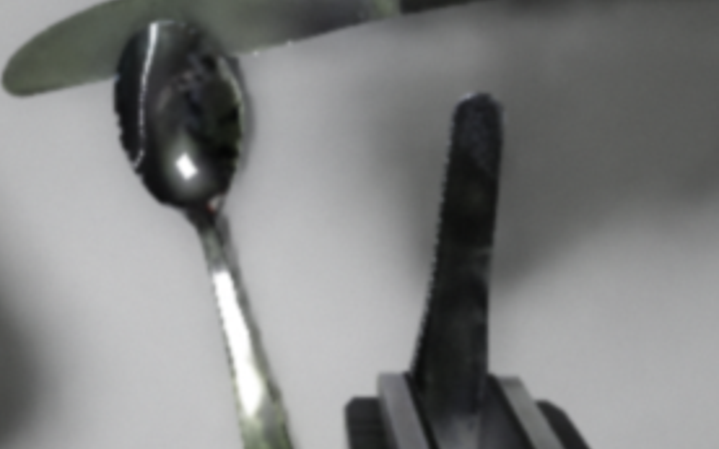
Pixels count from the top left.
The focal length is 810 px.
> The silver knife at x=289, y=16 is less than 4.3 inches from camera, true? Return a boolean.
false
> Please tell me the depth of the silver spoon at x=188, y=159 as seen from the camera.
7.5 inches
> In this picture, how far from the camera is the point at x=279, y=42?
7.7 inches
